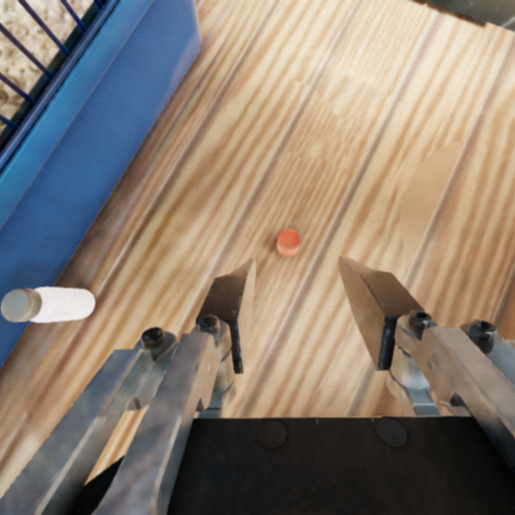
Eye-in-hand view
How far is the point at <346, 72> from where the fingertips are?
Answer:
Roughly 0.199 m.
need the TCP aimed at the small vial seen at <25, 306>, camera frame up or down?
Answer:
Down, in the camera frame.
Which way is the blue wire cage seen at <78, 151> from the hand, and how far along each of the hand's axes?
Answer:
It needs 0.139 m left, 0.049 m up and 0.065 m forward.
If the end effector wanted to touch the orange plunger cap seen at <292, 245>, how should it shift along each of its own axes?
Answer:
The fingertips will meet the orange plunger cap seen at <292, 245> after a gripper-frame move of 0.001 m right, 0.012 m down and 0.054 m forward.
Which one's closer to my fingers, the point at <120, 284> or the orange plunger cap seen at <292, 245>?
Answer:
closer: the orange plunger cap seen at <292, 245>
